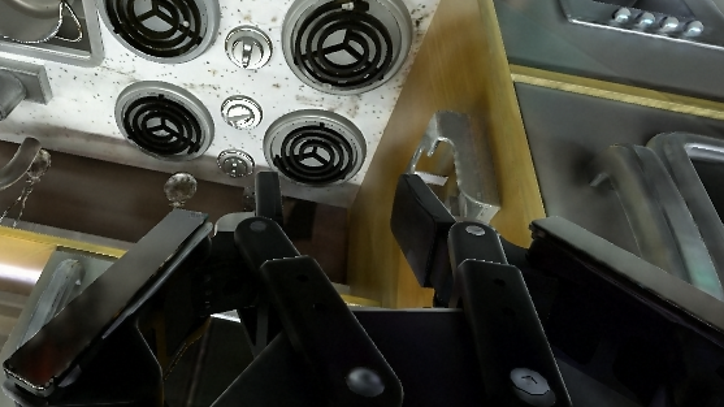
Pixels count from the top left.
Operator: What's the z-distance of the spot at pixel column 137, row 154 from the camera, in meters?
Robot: 0.660
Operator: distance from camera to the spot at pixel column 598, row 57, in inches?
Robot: 15.5
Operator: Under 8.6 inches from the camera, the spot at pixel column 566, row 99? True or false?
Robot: false
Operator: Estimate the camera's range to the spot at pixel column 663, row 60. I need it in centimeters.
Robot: 41.1
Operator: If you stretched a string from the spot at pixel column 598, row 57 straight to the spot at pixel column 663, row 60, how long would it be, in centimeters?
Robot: 5.1
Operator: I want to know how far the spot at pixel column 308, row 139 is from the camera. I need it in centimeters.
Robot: 63.0
